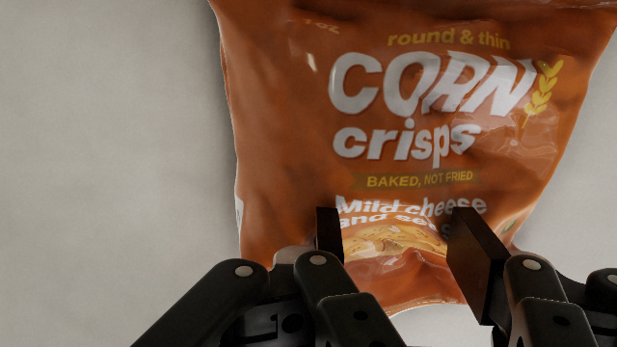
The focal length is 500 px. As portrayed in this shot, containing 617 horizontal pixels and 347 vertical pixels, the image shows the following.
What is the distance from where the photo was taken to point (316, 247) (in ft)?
0.460

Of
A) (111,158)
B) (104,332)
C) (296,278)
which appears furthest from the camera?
(104,332)

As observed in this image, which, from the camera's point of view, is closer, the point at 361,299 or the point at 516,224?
the point at 361,299

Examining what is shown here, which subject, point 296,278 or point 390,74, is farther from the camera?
point 390,74

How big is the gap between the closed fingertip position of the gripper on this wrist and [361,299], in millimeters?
74

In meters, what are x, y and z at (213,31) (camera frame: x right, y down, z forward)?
(-0.036, -0.054, 0.188)

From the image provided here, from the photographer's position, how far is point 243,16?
16.3cm

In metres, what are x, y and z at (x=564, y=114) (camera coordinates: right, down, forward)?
(0.086, -0.020, 0.167)

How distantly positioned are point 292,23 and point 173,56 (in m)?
0.058

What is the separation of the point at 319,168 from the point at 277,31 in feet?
0.151

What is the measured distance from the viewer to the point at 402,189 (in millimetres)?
157

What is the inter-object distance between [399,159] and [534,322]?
0.225 feet

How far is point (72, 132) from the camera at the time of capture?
0.200 metres

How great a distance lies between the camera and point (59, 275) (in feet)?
0.730

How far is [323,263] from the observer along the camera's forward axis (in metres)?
0.122

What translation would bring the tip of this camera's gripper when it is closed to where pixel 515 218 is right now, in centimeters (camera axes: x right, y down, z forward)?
(5.1, -0.2, 1.8)

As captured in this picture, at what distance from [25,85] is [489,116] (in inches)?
6.87

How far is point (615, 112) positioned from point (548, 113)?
5.6cm

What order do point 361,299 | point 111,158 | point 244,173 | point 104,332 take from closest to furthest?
point 361,299, point 244,173, point 111,158, point 104,332

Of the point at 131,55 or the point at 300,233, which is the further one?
the point at 131,55

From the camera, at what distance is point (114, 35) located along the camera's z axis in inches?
7.40

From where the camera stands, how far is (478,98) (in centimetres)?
16.3

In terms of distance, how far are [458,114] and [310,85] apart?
0.052m

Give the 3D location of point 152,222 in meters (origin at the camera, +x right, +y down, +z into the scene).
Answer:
(-0.067, 0.021, 0.214)

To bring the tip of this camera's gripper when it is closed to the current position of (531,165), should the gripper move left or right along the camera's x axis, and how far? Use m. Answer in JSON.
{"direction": "right", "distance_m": 0.052}

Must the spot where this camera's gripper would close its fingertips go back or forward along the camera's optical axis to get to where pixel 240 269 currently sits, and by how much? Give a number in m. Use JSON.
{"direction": "back", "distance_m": 0.054}

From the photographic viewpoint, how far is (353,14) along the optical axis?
6.53 inches
